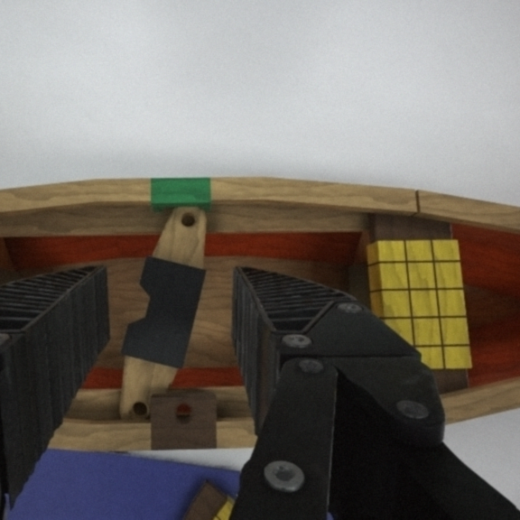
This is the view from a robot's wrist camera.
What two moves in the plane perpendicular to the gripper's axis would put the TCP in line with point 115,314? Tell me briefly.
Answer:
Shift 30 mm to the left and 21 mm down.
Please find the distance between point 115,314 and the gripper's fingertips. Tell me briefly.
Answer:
The distance from the fingertips to point 115,314 is 62 mm.
